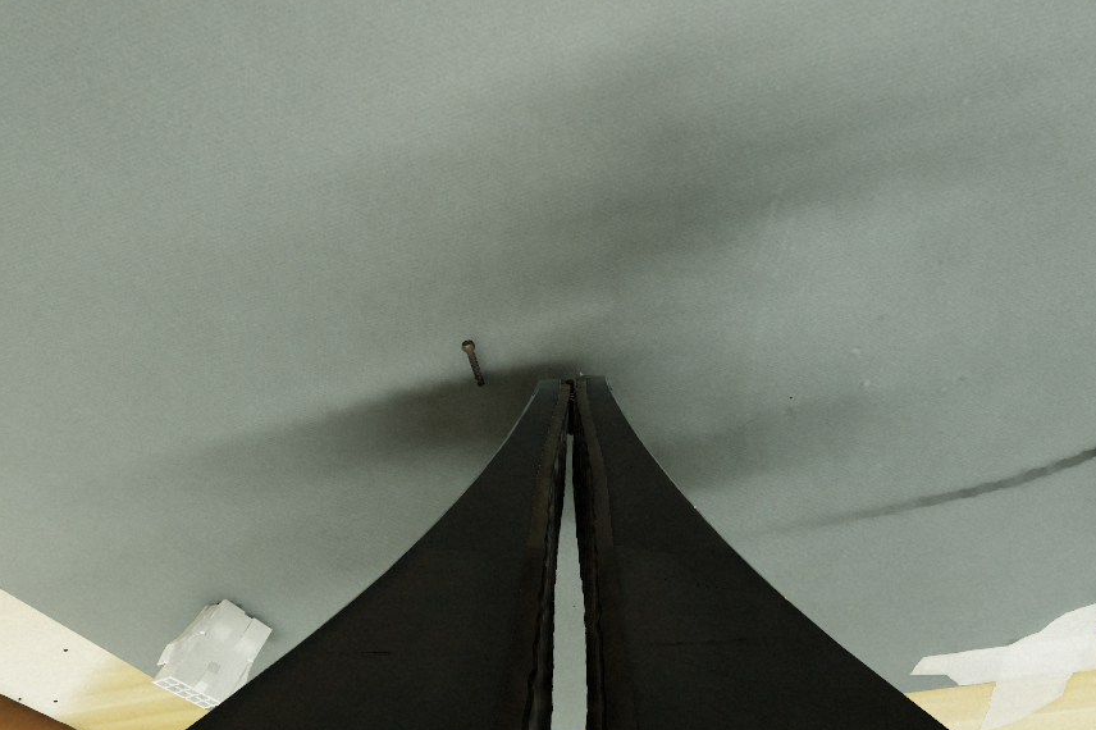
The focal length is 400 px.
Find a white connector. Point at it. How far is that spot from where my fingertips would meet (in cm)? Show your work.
Where the fingertips would meet: at (571, 413), depth: about 9.0 cm
White connector: at (229, 647), depth: about 15.1 cm
Ahead = object depth - fingertip depth = 15.1 - 9.0 = 6.1 cm
Right of the fingertips: about -12.9 cm
Down from the fingertips: about 10.1 cm
Straight-line distance = sqrt(ahead^2 + right^2 + down^2) = sqrt(6.1^2 + (-12.9)^2 + 10.1^2) = 17.5 cm
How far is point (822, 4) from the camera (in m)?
0.068
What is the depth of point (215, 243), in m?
0.090
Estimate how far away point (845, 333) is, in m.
0.098
